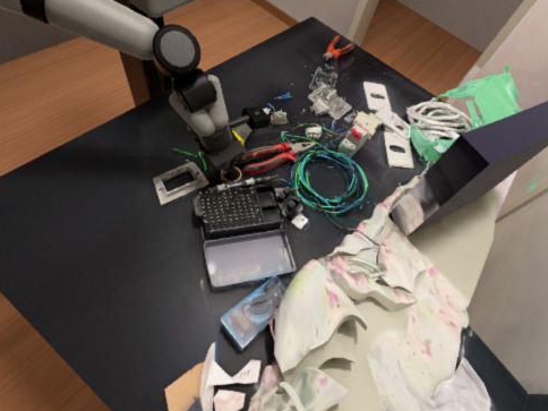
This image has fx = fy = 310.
the white scrap at <217, 377>-the black modules at <287, 206> closer to camera: The white scrap
the circuit breaker at <353, 144>-the dark box at <476, 156> closer to camera: The dark box
the black bit holder at <230, 210>-the green plastic bag at <488, 99> closer to camera: The black bit holder
the spot at pixel <396, 326>-the spot at pixel <510, 342> closer to camera: The spot at pixel <396, 326>
the spot at pixel <242, 393>-the spot at pixel <189, 170> closer to camera: The spot at pixel <242, 393>
the spot at pixel <433, 290> depth from viewpoint: 614 mm
